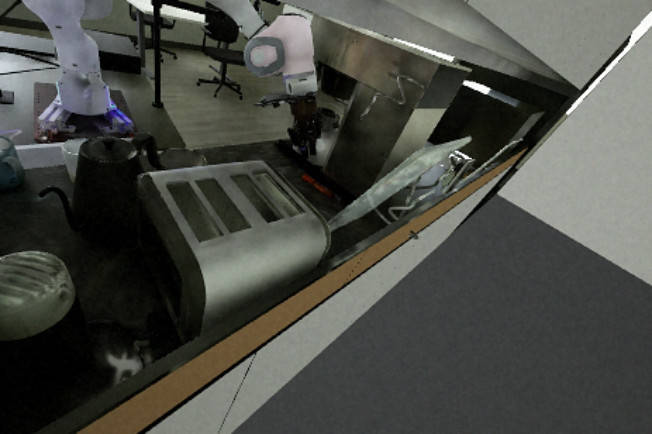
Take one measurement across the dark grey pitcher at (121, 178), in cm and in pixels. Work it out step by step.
True size ≈ 23.8 cm
Edges: (71, 229), (156, 145)
Apparent size = √((156 - 71)² + (229 - 145)²) = 120 px
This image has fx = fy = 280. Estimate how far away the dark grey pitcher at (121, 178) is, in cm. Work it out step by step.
Depth = focal length × true size / apparent size = 280 × 23.8 / 120 = 55.5 cm
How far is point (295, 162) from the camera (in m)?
1.021
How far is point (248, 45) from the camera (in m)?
0.692
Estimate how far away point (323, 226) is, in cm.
48.2
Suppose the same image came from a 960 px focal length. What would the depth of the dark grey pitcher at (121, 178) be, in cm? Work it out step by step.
Depth = focal length × true size / apparent size = 960 × 23.8 / 120 = 190.4 cm
